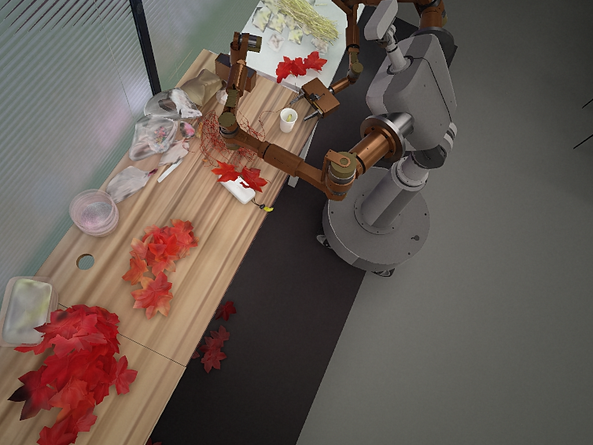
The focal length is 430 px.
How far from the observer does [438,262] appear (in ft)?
8.243

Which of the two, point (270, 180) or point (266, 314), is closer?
point (270, 180)

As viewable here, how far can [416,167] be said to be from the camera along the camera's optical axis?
65.45 inches

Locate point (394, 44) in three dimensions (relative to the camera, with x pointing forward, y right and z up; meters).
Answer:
(1.298, 0.298, 0.543)

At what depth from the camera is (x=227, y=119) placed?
52.92 inches

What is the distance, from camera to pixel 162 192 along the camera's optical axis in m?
1.615

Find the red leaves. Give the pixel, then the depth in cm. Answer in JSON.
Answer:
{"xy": [210, 351], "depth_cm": 212.1}

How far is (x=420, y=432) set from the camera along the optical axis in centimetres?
215.7

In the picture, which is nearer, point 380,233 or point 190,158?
point 190,158

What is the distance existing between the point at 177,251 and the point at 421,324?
147.2cm

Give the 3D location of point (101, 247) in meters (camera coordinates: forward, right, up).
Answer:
(1.505, -0.690, -0.088)

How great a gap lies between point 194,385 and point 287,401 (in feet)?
1.515

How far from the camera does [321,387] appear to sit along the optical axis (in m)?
2.162

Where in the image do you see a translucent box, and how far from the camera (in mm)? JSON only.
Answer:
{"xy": [24, 299], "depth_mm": 1312}

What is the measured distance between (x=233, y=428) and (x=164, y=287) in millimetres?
961

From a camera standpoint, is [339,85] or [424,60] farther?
[339,85]

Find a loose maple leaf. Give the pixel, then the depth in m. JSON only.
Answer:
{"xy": [141, 268], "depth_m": 1.461}

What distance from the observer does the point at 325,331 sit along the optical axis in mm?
2267

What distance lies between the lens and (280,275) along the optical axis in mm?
2339

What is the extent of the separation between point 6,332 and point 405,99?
137.7 cm
